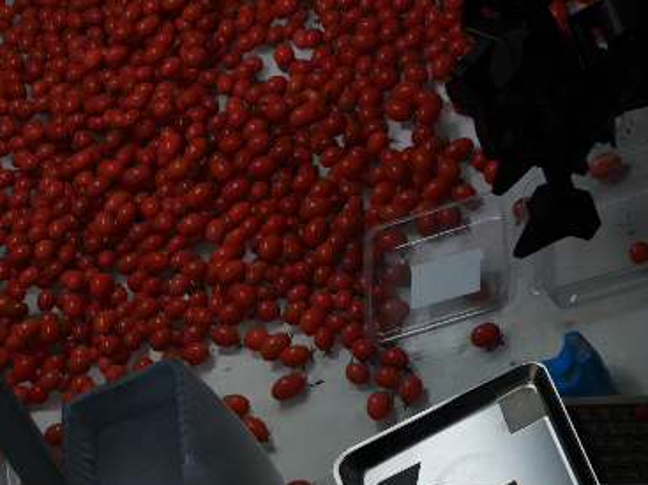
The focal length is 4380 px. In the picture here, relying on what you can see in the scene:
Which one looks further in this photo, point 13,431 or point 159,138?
point 159,138

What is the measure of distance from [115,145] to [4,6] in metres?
0.339

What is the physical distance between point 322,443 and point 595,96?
0.597 m

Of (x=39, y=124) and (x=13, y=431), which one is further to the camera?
(x=39, y=124)

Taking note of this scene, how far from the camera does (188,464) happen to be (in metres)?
4.132

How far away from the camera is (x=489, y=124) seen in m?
4.085

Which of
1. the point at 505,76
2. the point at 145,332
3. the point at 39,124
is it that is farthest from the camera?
the point at 39,124

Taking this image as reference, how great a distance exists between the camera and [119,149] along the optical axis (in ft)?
15.958

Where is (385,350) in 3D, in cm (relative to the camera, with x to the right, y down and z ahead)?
(6.3, 11.1, 449.8)

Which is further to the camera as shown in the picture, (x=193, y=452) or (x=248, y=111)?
(x=248, y=111)

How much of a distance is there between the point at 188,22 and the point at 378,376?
2.116ft

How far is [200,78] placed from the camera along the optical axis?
488.5cm

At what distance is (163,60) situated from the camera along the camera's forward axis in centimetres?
491.1

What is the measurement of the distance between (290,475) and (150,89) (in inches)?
23.68

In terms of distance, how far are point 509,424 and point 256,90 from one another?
740 millimetres

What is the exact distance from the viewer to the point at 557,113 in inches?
161.00

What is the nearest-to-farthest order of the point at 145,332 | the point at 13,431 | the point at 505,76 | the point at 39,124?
the point at 13,431 < the point at 505,76 < the point at 145,332 < the point at 39,124

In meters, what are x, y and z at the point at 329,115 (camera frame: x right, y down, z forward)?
(0.006, -0.137, 4.706)

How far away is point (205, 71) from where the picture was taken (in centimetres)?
488.6

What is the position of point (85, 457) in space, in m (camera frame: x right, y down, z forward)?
(-0.230, 0.208, 4.236)

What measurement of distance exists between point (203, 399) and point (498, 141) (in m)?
0.396

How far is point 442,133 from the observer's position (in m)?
4.716

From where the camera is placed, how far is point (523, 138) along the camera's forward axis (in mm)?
4061
